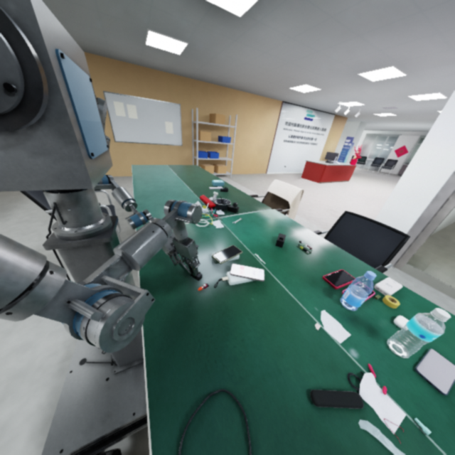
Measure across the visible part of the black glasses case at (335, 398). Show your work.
Actual span ≈ 14.2 cm
Opposite edges: (310, 398), (362, 400)
Span in the image = sqrt((362 - 310)^2 + (400 - 398)^2) = 52 px
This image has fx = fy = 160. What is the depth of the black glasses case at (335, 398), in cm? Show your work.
Depth = focal length * actual span / span in the image = 160 * 14.2 / 52 = 43.7 cm
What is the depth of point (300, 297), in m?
0.735
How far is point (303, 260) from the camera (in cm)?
96.8
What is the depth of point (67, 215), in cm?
41.8
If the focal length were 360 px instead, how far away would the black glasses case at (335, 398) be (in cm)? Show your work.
Depth = focal length * actual span / span in the image = 360 * 14.2 / 52 = 98.3 cm
